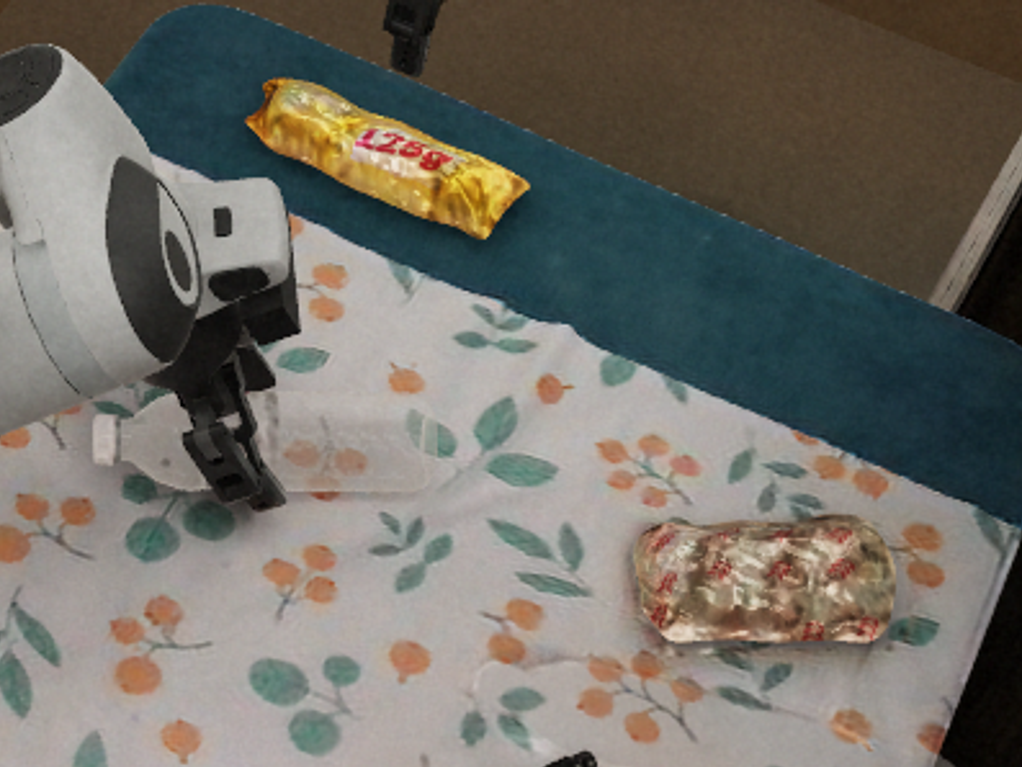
Prompt: Work out how long the yellow snack packet near x=402, y=153 is. Round it. Reply in plain English.
Response: Around 0.2 m, longest side.

